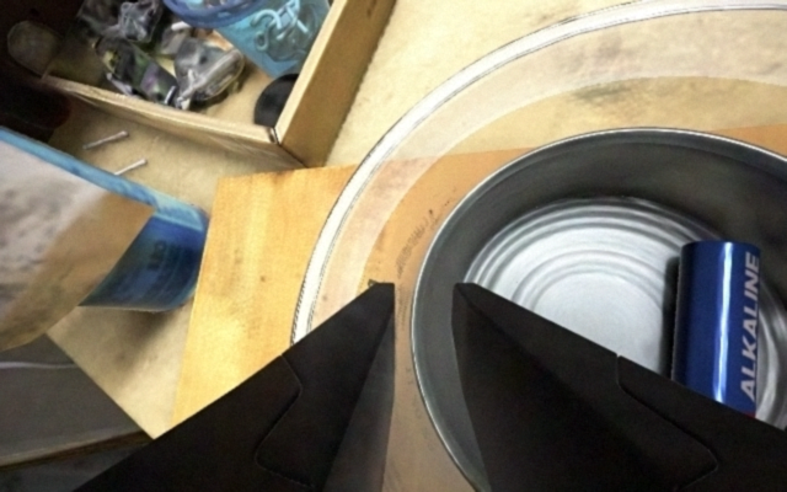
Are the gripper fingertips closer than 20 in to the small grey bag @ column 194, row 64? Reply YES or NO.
YES.
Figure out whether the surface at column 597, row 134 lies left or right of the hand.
Easy: right.
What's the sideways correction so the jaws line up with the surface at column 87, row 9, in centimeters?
Just about 23.3 cm left.
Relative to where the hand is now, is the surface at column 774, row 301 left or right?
The surface at column 774, row 301? right.
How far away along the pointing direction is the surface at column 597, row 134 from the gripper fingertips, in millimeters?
It's 16 mm.
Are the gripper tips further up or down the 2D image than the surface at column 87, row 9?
In the 2D image, the gripper tips appear further down.
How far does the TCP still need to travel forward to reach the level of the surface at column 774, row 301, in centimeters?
Close to 0.9 cm.
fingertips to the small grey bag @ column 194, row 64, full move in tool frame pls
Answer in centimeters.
The gripper should go 13.4 cm left, 7.4 cm up and 18.0 cm forward.
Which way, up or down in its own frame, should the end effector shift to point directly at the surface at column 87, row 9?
In the gripper's own frame, pointing straight at the surface at column 87, row 9 requires the gripper to move up.
